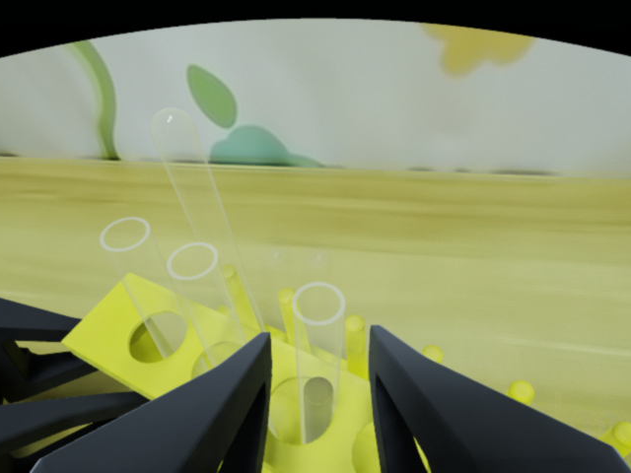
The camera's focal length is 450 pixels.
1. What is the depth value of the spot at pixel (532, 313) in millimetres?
263 mm
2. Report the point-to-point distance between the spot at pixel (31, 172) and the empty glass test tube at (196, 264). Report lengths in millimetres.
361 mm
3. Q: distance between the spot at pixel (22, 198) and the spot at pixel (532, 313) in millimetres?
408 mm
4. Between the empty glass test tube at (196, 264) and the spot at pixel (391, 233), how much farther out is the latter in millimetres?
181 mm
